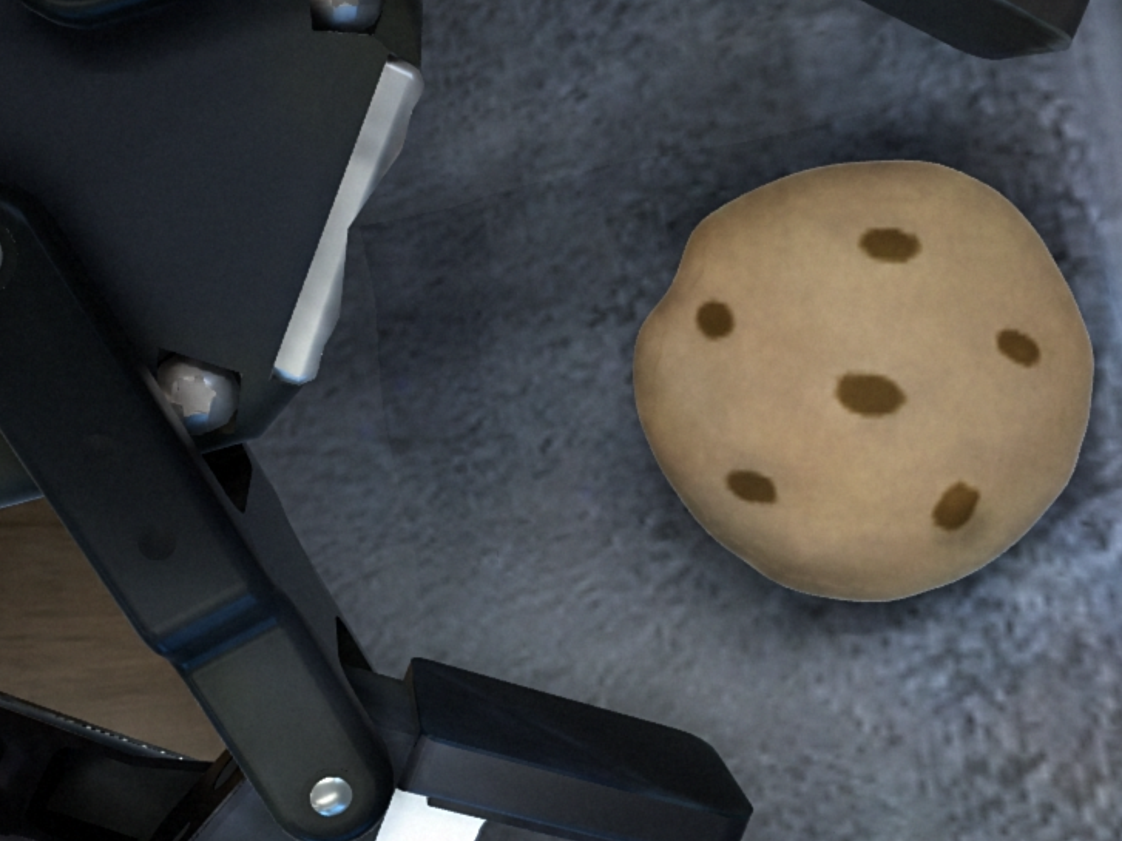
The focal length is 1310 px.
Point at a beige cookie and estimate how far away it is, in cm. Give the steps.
Pixel: (897, 304)
Edges: (666, 479), (1064, 280)
Size in the image = sqrt((1064 - 666)^2 + (479 - 280)^2) = 445 px
Physical size ≈ 5.1 cm
Distance = focal length * physical size / size in the image = 1310 * 5.1 / 445 = 15.0 cm
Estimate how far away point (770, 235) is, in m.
0.145
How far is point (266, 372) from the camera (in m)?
0.117
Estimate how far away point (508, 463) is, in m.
0.189
